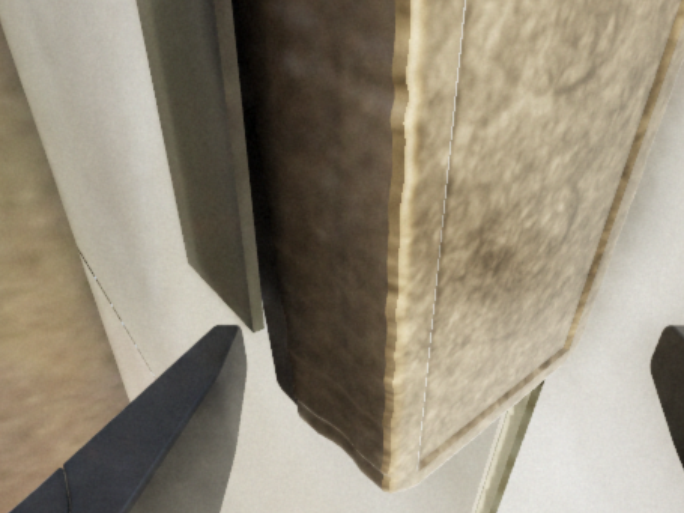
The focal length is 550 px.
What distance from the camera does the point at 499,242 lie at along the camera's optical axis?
65 millimetres

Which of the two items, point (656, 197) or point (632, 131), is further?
point (656, 197)

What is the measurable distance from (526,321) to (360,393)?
2.9 cm

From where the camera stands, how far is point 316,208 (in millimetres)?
60

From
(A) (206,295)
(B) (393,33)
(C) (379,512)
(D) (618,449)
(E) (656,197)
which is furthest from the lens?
(A) (206,295)

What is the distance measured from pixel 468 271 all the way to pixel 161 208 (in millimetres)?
373

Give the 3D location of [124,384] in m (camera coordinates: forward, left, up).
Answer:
(1.242, 0.486, -0.287)

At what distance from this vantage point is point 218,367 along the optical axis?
79 mm

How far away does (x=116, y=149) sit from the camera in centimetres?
46.3

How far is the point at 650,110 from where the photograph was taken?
0.072 metres

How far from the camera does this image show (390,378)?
0.215 ft

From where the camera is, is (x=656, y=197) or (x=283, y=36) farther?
(x=656, y=197)

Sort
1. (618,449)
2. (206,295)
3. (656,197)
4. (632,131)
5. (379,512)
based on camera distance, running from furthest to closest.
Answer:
1. (206,295)
2. (379,512)
3. (618,449)
4. (656,197)
5. (632,131)

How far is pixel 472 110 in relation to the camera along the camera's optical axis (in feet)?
0.163

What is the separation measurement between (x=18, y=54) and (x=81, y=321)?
529 mm

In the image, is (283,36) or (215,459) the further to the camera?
(215,459)

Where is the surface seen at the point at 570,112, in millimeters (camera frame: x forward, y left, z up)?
(61, -26, 16)

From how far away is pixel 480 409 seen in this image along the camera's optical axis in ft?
0.295

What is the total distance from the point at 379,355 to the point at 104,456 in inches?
1.32

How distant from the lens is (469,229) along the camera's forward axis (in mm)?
60

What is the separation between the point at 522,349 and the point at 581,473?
0.074 meters

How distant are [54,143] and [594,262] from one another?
83.0 cm

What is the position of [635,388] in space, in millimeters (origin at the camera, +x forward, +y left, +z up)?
(117, -65, -29)
